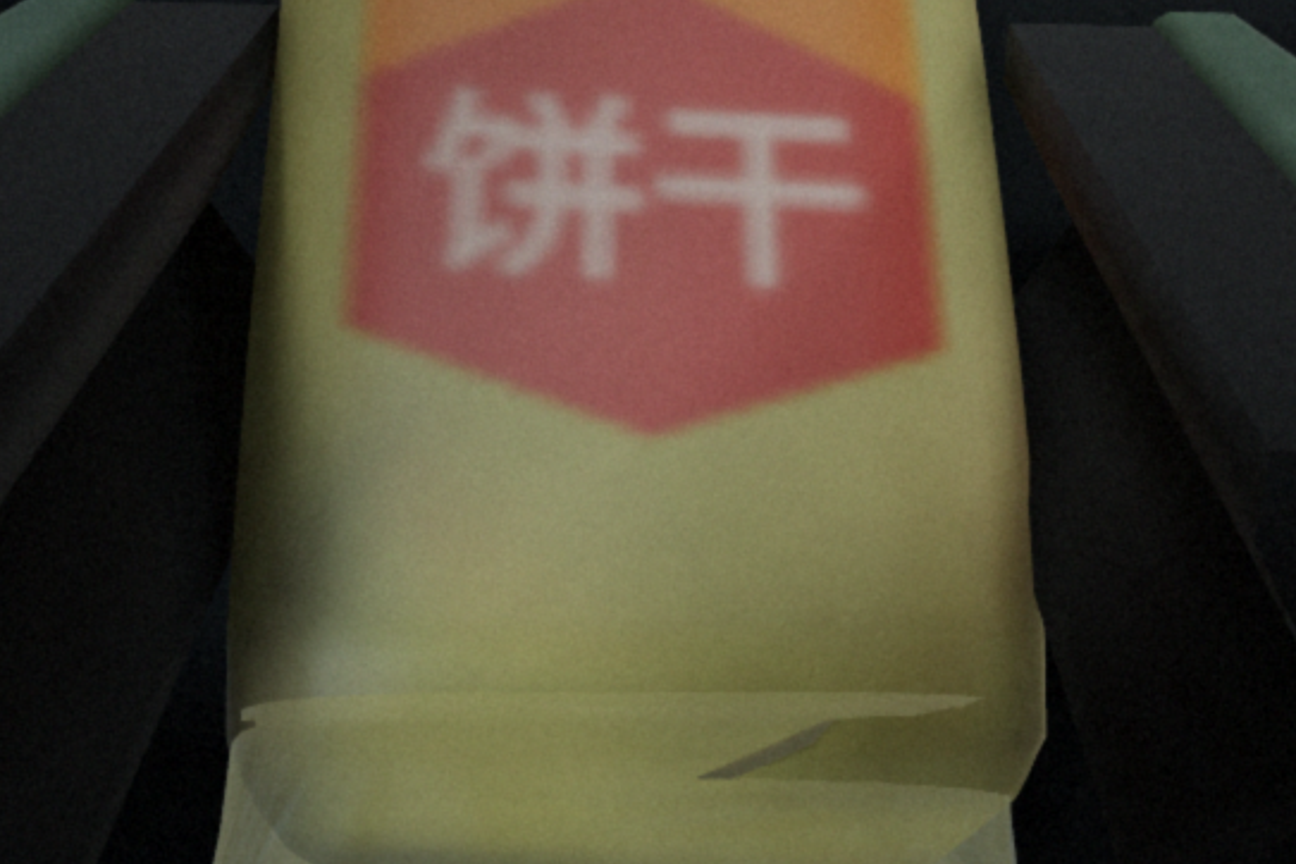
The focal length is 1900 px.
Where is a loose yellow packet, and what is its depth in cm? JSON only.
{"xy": [612, 182], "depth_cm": 9.1}
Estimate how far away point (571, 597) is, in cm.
8.3
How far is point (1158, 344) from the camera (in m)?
0.066
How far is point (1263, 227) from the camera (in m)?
0.071
